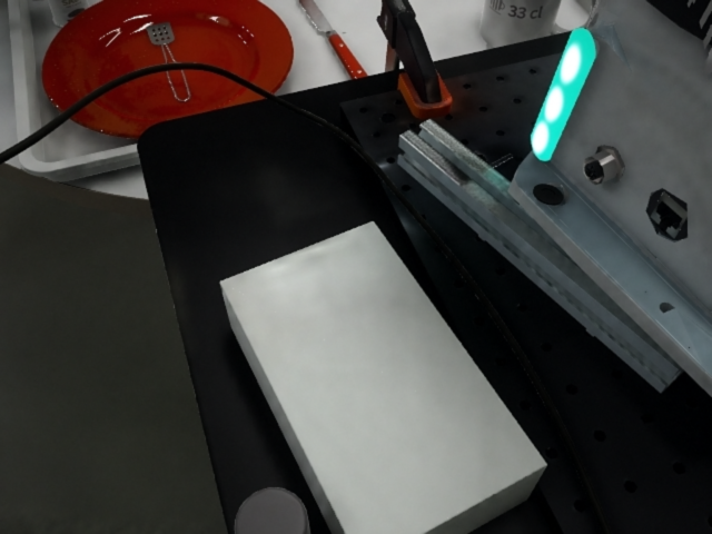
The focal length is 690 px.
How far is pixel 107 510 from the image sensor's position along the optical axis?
1187 millimetres

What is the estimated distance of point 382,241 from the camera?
1.159ft

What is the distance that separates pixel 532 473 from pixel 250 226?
0.723 feet

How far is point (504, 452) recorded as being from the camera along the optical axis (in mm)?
285

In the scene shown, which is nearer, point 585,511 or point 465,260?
point 585,511

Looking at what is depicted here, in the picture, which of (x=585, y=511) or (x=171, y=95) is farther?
(x=171, y=95)

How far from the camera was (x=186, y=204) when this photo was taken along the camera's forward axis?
0.427 metres

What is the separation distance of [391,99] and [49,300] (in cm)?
120.7

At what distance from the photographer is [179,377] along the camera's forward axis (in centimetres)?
134.3

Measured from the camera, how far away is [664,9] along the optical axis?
0.267 meters

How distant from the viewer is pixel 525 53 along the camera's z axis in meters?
0.521

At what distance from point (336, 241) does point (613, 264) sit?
0.134 meters

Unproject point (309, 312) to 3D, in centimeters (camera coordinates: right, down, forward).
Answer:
(-2.2, 2.1, 32.7)

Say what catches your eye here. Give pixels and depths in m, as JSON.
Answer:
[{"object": "small white carton", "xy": [378, 357], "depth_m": 0.312}, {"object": "red handled knife", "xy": [348, 57], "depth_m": 0.734}, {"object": "small slotted turner", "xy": [171, 36], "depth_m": 0.764}]

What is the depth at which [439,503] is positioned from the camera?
272 mm

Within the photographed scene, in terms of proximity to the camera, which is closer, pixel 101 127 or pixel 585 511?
pixel 585 511

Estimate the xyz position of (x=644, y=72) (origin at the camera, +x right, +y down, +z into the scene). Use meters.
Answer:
(0.118, -0.079, 0.280)

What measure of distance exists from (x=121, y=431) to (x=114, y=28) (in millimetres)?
784
